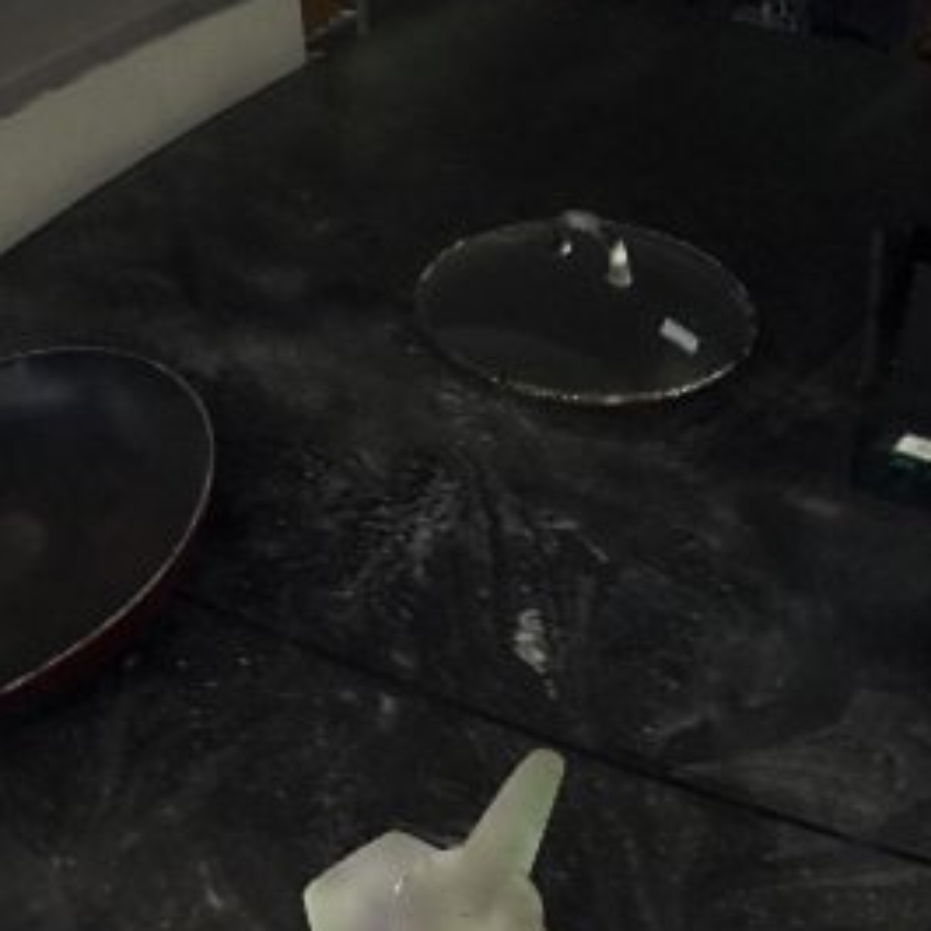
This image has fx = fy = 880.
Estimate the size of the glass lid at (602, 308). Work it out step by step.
Physical span ≈ 23.5 cm
Endpoints: (417, 308), (755, 308)
Span in the image = 755 - 417 = 338 px
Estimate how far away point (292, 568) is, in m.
0.44
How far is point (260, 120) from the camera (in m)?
0.90
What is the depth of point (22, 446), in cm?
51.7
